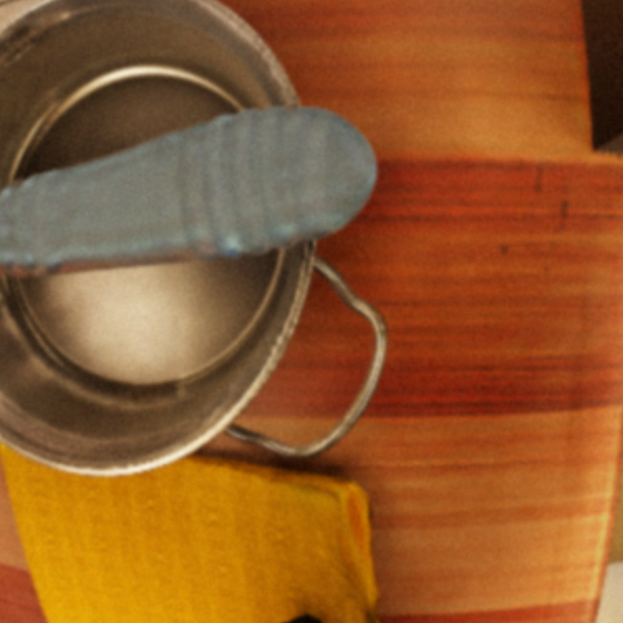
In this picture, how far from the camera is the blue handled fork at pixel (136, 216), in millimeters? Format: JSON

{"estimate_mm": 85}

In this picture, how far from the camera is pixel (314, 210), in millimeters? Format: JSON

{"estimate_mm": 75}

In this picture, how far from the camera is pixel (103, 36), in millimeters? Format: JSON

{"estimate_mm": 104}

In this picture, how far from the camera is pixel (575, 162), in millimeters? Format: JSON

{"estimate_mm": 109}

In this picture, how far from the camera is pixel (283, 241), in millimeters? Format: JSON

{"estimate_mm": 79}

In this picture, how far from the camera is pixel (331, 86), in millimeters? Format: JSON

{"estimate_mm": 115}

